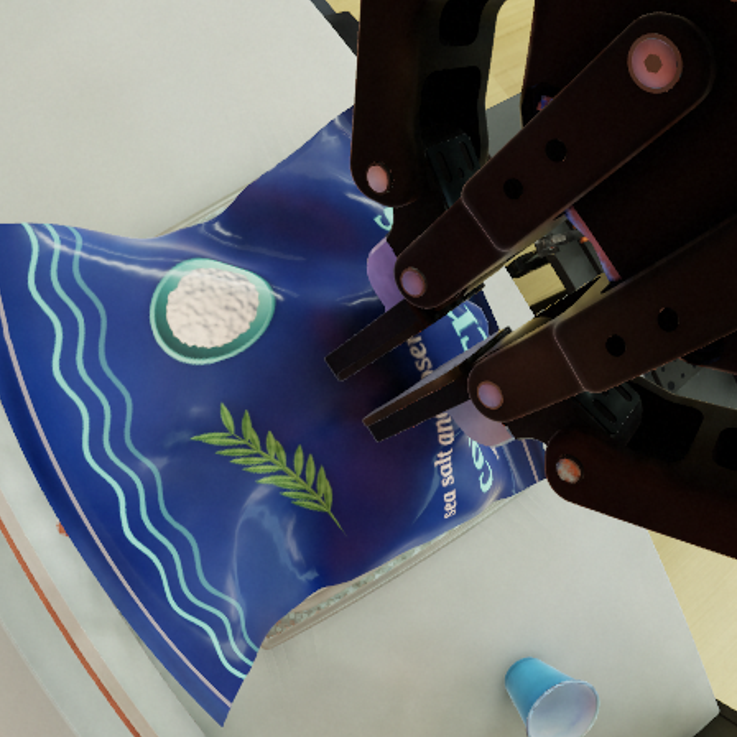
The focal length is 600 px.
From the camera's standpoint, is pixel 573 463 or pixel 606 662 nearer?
pixel 573 463

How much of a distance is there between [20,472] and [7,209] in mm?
327

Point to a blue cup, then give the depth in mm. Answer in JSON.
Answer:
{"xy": [532, 688], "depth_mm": 586}

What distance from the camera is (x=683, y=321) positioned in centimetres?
6.9

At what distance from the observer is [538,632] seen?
67.6 centimetres

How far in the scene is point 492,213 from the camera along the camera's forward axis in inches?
3.24

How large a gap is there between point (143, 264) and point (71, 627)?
523 millimetres

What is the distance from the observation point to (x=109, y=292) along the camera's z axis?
0.128 meters

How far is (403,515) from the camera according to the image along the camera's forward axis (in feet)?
0.495

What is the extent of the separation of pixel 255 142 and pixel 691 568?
1775mm

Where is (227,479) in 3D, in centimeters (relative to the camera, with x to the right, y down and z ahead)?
(-3.4, 2.8, 14.3)

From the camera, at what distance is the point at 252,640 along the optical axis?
0.459 feet

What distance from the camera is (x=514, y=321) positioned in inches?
27.59

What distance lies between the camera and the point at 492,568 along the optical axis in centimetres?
67.3

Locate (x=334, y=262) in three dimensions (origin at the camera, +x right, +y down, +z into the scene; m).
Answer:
(-0.008, -0.027, 0.150)

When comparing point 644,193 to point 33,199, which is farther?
point 33,199

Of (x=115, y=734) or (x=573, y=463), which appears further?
(x=115, y=734)

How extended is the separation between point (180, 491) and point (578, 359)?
3.88 inches
